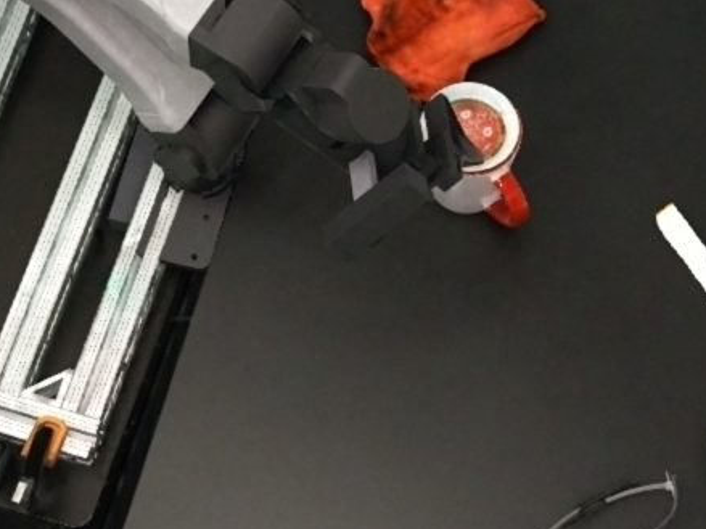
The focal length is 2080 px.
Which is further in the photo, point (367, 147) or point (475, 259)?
point (475, 259)

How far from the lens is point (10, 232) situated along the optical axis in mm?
1959

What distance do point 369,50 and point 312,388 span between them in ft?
1.09

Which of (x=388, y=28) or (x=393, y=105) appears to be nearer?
(x=393, y=105)

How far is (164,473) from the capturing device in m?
1.83

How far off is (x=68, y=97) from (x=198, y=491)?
42.5 cm

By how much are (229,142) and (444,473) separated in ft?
1.14

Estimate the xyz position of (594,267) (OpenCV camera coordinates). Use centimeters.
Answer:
(22.0, 0.3, 189.7)

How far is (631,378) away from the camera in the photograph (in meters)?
1.86

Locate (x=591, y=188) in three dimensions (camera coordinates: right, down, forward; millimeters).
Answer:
(221, -70, 1924)

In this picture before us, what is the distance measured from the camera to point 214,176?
1.83 meters

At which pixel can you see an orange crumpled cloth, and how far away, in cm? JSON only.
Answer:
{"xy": [430, 57], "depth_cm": 195.3}

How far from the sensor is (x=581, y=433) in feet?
6.04

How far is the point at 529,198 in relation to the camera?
1.92 m

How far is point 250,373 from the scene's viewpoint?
1866mm

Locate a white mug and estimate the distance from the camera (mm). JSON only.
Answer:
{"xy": [486, 182], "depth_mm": 1838}

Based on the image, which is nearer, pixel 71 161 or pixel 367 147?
pixel 367 147

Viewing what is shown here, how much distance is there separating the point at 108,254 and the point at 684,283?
0.54m

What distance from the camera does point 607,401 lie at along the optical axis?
185.2 centimetres
